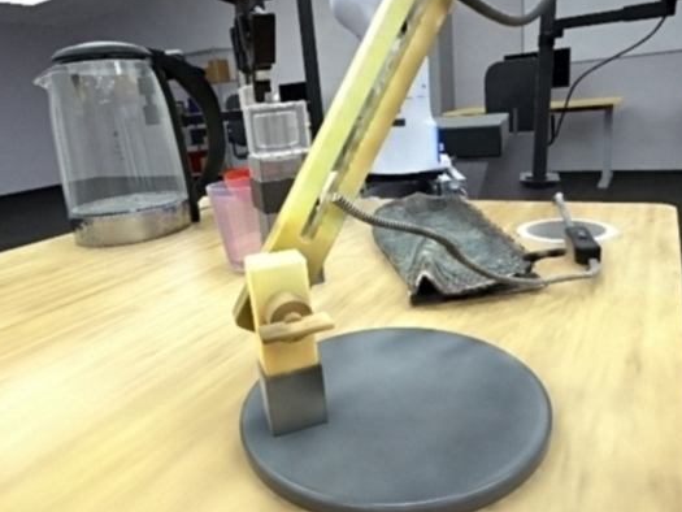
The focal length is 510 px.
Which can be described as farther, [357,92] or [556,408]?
[556,408]

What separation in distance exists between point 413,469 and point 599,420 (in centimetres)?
9.4

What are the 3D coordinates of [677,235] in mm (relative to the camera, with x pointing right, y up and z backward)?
(312, 19, -466)

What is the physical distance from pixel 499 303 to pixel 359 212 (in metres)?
0.181

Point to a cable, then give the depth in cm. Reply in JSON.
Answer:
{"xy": [578, 238], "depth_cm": 43.1}

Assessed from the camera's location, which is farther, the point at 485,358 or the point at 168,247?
the point at 168,247

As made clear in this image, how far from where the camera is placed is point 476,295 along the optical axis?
1.210 ft

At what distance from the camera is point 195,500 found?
207 mm

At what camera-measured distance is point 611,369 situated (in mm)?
267

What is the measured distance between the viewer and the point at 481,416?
22.7cm

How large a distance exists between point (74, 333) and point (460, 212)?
0.368m

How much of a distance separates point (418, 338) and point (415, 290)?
63mm

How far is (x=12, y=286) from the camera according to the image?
518 mm

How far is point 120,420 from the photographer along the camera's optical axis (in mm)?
267

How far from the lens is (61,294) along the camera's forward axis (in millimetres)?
478

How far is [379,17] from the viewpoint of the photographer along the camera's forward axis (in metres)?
0.214

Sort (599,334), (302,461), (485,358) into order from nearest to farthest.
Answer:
1. (302,461)
2. (485,358)
3. (599,334)

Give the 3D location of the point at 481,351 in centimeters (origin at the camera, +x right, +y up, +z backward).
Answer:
(7.8, -5.3, -28.2)

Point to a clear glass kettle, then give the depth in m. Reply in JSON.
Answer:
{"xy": [137, 143], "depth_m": 0.624}
